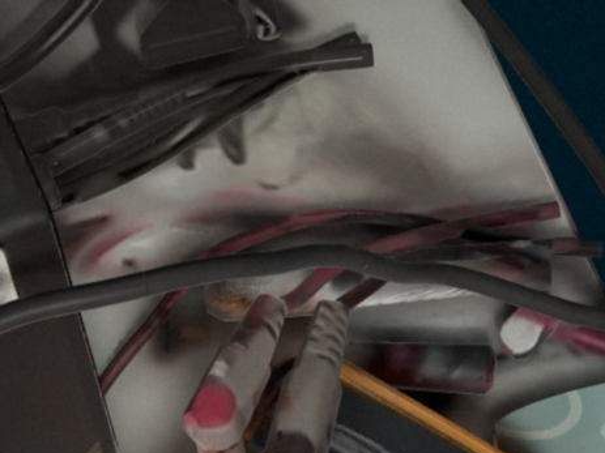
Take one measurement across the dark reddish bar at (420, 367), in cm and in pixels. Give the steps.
Actual size ≈ 1.1 cm
Edge pixels: (420, 390), (421, 342)
Size in pixels = √((421 - 420)² + (390 - 342)²) = 48 px
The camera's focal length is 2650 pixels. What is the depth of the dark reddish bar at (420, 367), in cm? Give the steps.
Depth = focal length × actual size / size in pixels = 2650 × 1.1 / 48 = 60.7 cm
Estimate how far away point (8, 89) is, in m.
0.668
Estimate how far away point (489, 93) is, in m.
0.666
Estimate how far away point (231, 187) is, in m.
0.655
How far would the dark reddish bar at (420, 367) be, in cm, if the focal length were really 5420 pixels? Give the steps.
Depth = focal length × actual size / size in pixels = 5420 × 1.1 / 48 = 124.2 cm
